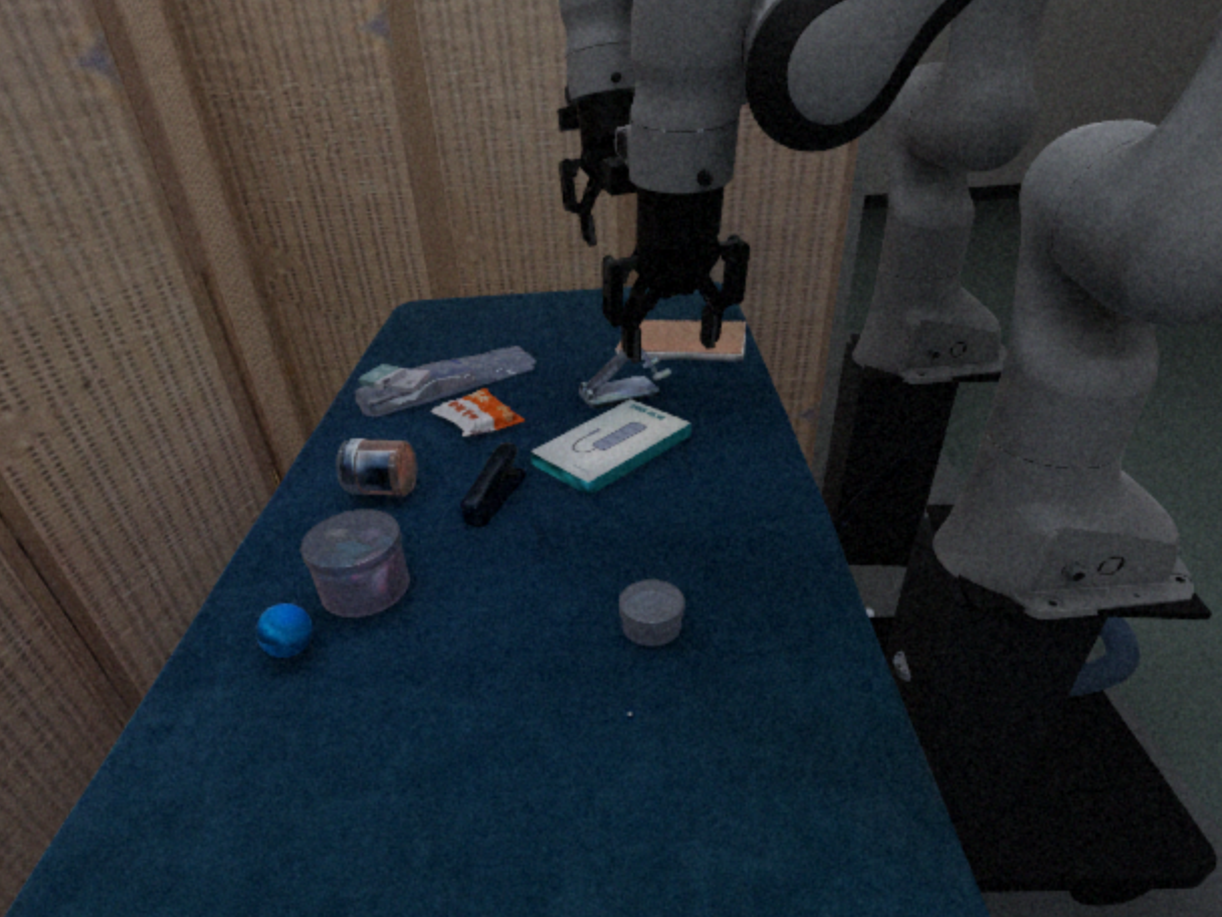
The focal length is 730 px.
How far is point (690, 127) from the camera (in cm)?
56.2
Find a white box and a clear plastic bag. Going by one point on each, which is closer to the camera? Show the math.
White box: pixel (561, 457), depth ≈ 94.7 cm
Clear plastic bag: pixel (493, 367), depth ≈ 120.6 cm
Comparison: 94.7 < 120.6
Answer: white box
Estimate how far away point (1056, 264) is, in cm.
59.4
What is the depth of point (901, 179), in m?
1.004
